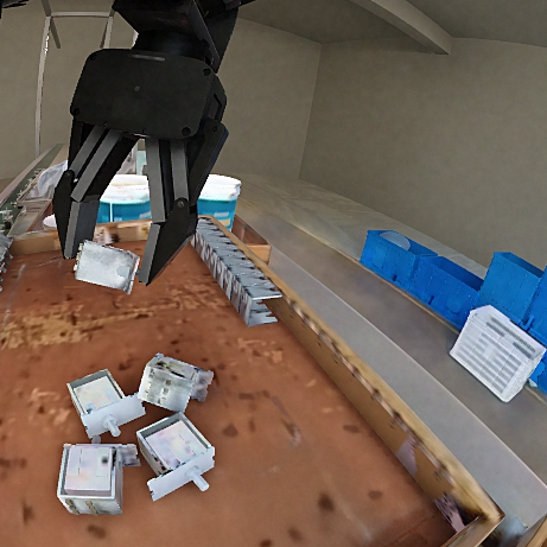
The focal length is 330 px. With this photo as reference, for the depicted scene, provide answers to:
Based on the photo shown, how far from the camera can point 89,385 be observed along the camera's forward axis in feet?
0.60

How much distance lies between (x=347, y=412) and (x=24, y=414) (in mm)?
230

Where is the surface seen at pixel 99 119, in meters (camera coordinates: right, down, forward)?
(-0.092, -0.087, 0.152)

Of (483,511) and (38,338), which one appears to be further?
(38,338)

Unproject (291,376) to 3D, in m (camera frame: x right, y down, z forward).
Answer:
(0.015, 0.080, 0.252)

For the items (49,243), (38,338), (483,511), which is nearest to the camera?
(483,511)

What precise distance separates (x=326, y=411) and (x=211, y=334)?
121mm

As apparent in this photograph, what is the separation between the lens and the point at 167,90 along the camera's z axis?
0.493ft

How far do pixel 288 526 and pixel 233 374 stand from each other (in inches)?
4.90

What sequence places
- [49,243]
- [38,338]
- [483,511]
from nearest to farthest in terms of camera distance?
[483,511], [38,338], [49,243]

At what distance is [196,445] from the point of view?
16.0 centimetres

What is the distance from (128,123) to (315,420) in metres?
0.22

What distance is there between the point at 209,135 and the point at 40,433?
21.1 centimetres

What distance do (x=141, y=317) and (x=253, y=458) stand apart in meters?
0.17

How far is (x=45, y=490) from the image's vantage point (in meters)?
0.13

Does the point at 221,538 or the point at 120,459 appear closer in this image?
the point at 221,538

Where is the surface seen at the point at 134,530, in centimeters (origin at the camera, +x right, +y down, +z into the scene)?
(-6.8, 13.0, 12.3)

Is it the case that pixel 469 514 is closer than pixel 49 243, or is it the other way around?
pixel 469 514

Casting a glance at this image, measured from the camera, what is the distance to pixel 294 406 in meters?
0.22

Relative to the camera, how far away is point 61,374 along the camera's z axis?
20.9cm

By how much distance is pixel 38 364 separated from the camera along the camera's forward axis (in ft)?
0.69

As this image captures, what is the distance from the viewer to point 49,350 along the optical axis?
228 mm

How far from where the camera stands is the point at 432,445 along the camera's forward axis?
0.554ft
